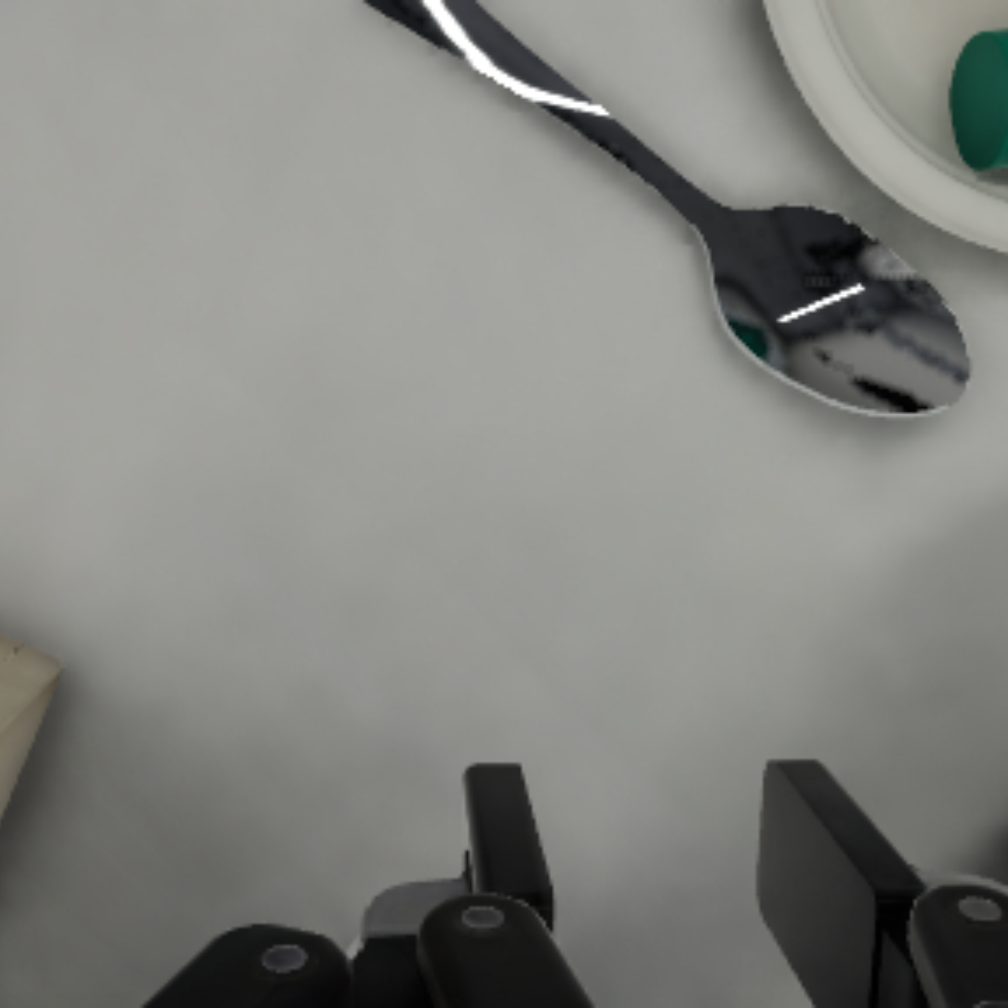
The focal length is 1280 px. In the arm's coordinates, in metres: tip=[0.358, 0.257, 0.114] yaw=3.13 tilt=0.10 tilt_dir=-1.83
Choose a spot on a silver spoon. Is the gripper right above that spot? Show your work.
Silver spoon: pixel (838, 337)
Spot straight below the gripper: (515, 618)
Offset right in the image ≈ 0.072 m
Offset up in the image ≈ 0.066 m
Image right, in the arm's axes = (cos(yaw), sin(yaw)) = (cos(3.13), sin(3.13)) = (-1.000, 0.012)
Image up, in the arm's axes = (-sin(yaw), cos(yaw)) = (-0.012, -1.000)
Move = offset right × image right + offset up × image up = 0.072 × (-1.000, 0.012) + 0.066 × (-0.012, -1.000) = (-0.073, -0.065) m
Goal = tip + move = (0.358, 0.257) + (-0.073, -0.065) = (0.285, 0.192) m
Distance to move = √((-0.073)² + (-0.065)²) = 0.098 m
Lined up (within 0.02 m)? 0.098 ≥ 0.02, so no
